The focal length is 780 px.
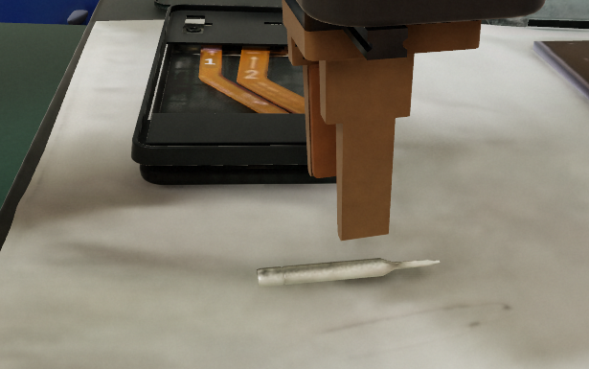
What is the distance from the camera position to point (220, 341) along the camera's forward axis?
213mm

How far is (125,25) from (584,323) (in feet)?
1.049

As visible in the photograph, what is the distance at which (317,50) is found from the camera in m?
0.156

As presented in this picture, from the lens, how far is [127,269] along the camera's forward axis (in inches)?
9.54

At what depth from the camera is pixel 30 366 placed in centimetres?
20.3

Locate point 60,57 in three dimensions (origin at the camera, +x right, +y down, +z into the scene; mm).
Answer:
(-182, -99, 659)

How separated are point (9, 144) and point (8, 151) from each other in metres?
0.011

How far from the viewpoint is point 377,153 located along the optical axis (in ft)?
0.637

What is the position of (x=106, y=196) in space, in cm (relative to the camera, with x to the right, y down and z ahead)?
(-6.4, 0.4, 28.3)

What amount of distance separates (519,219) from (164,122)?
0.447ft

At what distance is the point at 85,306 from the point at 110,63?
19.8 cm

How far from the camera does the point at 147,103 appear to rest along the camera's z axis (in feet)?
1.047

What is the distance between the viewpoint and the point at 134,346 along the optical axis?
210 mm

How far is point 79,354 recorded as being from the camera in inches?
8.16
